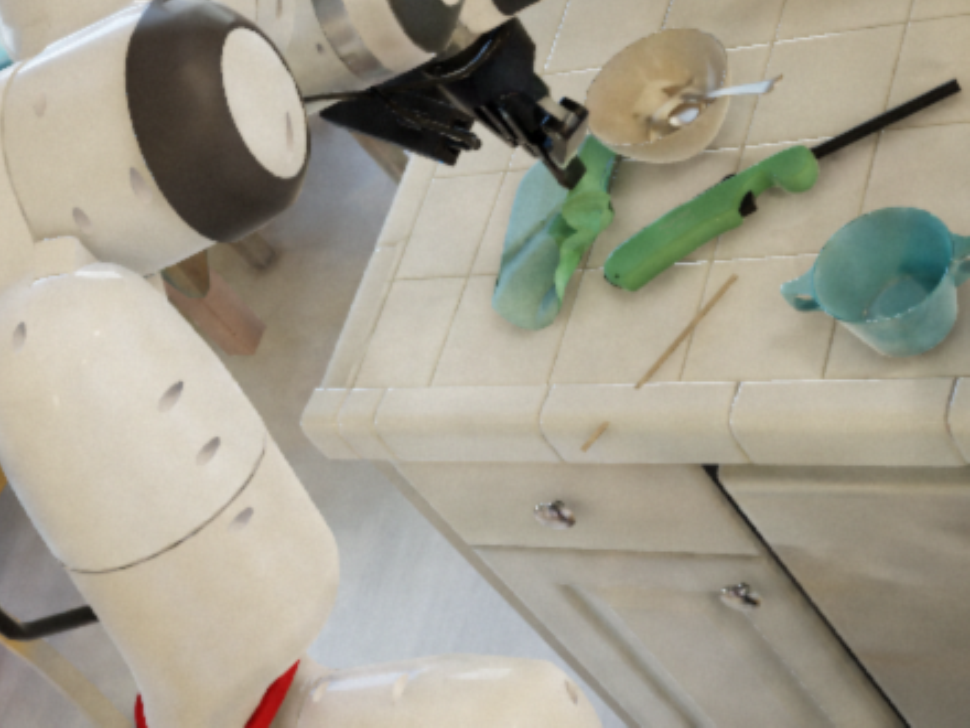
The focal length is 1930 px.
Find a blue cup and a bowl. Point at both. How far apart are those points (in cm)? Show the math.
Blue cup: pixel (918, 265), depth ≈ 134.6 cm
Bowl: pixel (673, 71), depth ≈ 158.9 cm
Gap in the image plane ≈ 20.2 cm
Depth gap = 158.9 − 134.6 = 24.3 cm
Total distance = √(gap in the image plane² + depth gap²) = √(20.2² + 24.3²) = 31.6 cm
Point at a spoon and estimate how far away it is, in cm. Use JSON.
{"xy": [684, 113], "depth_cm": 157.0}
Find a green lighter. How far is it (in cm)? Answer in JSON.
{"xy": [644, 265], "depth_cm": 148.8}
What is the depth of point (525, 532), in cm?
165.8
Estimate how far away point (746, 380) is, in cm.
139.2
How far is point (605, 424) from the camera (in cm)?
143.8
